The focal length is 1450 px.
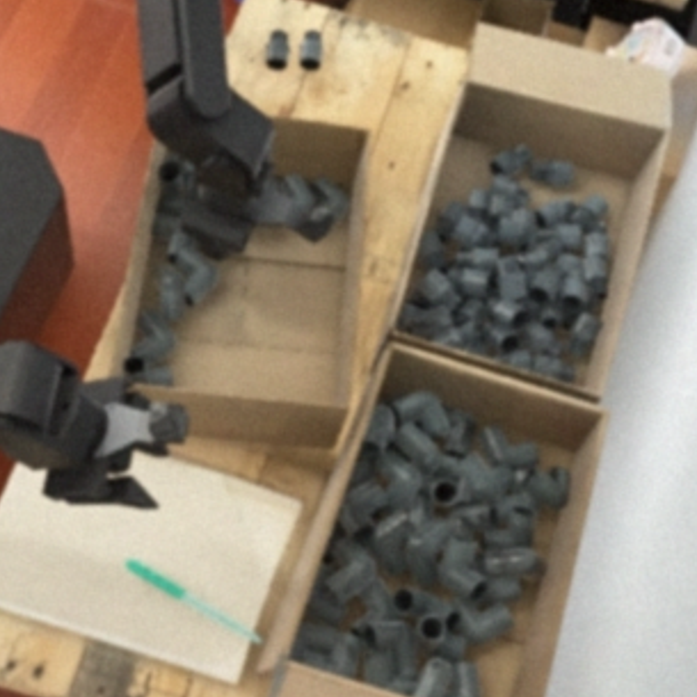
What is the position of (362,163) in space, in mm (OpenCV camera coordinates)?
(14, -192, 1505)

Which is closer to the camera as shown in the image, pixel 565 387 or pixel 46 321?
pixel 565 387

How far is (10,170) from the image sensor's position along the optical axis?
195.1cm

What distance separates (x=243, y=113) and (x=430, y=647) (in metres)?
0.51

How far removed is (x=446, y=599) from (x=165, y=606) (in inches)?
10.36

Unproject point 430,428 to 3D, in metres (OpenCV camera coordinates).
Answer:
(0.079, 0.077, 1.409)

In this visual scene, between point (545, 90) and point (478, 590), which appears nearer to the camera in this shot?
point (478, 590)

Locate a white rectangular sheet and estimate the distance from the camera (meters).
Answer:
(204, 547), 1.376 meters

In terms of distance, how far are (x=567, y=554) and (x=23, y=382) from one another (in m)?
0.52

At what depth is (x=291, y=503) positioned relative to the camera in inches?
55.32

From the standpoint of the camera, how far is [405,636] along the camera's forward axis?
52.07 inches

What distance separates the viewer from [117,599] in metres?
1.34

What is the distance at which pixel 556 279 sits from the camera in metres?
1.49

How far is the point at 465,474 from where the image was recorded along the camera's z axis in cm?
138.7

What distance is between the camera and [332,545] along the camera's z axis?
1.36 meters

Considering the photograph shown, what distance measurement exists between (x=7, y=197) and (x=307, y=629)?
34.19 inches

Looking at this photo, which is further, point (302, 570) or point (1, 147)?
point (1, 147)

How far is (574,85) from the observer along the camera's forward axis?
155.0 centimetres
